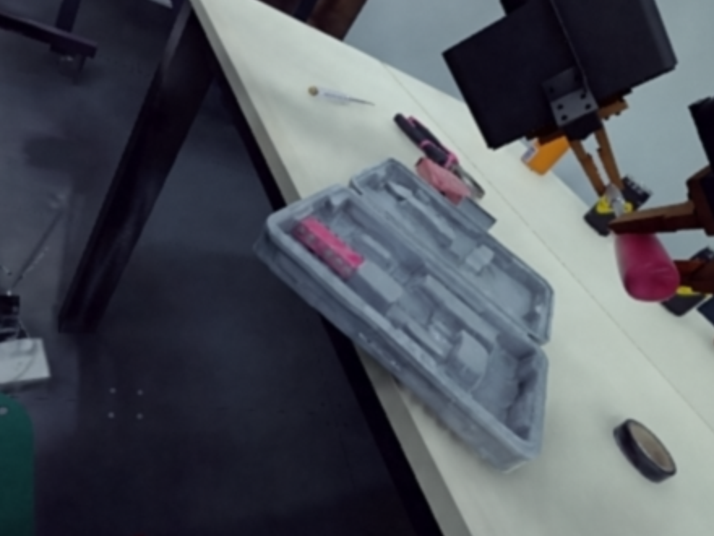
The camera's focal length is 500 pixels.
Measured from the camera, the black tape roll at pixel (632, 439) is 371 mm away.
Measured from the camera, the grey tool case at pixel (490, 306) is 365 mm away.
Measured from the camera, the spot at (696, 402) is 540 mm away.
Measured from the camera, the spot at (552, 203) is 846 mm away.
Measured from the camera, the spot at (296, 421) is 1194 mm away.
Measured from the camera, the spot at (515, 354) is 368 mm away.
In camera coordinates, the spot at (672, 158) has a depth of 970 mm.
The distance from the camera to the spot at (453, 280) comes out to 367 mm.
